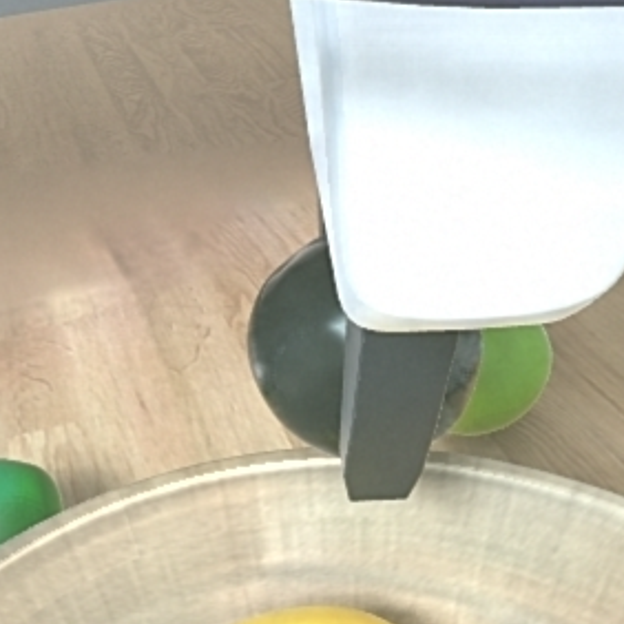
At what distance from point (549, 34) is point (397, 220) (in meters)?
0.025

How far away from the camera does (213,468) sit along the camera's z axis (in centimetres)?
28.4

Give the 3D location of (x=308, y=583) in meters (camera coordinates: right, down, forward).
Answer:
(-0.001, 0.095, 0.292)

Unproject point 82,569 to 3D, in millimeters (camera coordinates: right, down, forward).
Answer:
(-74, 83, 265)

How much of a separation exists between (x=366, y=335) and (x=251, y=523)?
0.134 m

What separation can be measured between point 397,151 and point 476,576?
21.5 centimetres

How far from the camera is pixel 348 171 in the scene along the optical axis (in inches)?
4.24

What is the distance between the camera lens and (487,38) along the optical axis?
3.96 inches

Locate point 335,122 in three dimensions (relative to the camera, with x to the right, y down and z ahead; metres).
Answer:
(0.002, -0.021, 0.106)

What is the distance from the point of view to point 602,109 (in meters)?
0.105

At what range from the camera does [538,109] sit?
0.343 ft

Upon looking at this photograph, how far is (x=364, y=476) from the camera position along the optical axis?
0.221m

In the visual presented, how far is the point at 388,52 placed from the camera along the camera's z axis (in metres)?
0.100

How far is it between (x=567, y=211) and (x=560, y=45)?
0.020 m

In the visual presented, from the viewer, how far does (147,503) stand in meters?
0.275

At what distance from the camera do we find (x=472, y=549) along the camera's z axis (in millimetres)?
286

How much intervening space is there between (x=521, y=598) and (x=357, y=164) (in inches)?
8.57
